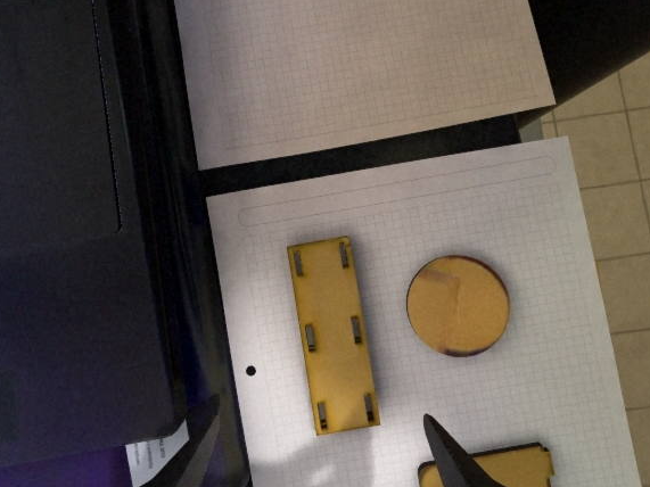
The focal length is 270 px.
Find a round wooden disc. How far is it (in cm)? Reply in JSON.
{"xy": [457, 288], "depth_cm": 15.0}
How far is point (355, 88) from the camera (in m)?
0.16
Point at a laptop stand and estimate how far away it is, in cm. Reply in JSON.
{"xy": [182, 190], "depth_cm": 14.5}
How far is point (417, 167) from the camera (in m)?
0.16
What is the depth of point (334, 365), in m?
0.15
